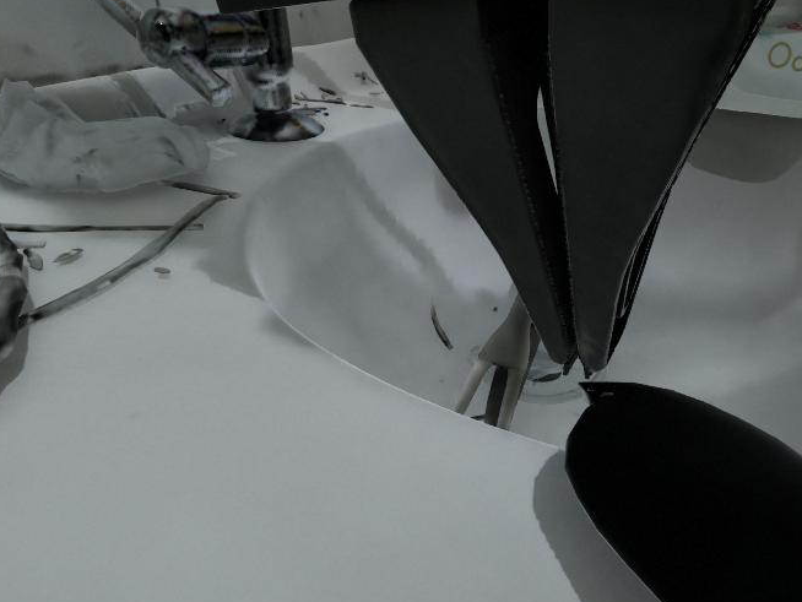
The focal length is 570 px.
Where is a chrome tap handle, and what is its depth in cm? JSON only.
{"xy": [177, 31], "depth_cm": 19.6}
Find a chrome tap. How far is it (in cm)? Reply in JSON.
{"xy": [269, 82], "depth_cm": 24.4}
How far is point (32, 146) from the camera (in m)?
0.18
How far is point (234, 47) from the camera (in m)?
0.22
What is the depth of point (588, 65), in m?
0.06
